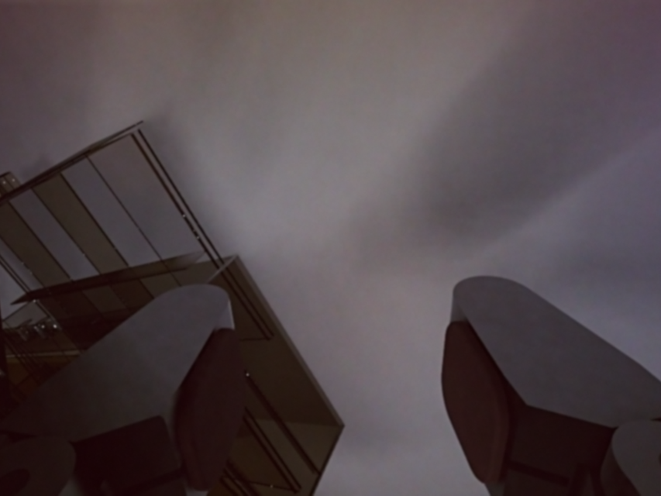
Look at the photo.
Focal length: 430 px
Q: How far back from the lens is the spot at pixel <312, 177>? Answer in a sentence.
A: The camera is separated from the spot at pixel <312, 177> by 6.6 inches.
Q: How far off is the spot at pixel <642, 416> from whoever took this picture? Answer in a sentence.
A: The scene depth at the spot at pixel <642, 416> is 2.9 inches.
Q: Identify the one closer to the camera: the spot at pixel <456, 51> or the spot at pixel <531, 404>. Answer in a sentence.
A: For the spot at pixel <456, 51> versus the spot at pixel <531, 404>, closer to the camera is the spot at pixel <531, 404>.
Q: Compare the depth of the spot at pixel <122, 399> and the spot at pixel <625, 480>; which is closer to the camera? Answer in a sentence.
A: Depth-wise, of the spot at pixel <122, 399> and the spot at pixel <625, 480>, the nearer is the spot at pixel <625, 480>.
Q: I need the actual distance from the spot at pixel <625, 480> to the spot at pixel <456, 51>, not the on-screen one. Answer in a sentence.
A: The actual distance between the spot at pixel <625, 480> and the spot at pixel <456, 51> is close to 4.3 inches.
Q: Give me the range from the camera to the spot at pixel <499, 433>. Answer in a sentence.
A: The camera sees the spot at pixel <499, 433> at a depth of 3.3 inches.
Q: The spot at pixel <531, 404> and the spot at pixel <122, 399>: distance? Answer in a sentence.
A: The direct distance between the spot at pixel <531, 404> and the spot at pixel <122, 399> works out to 3.0 inches.
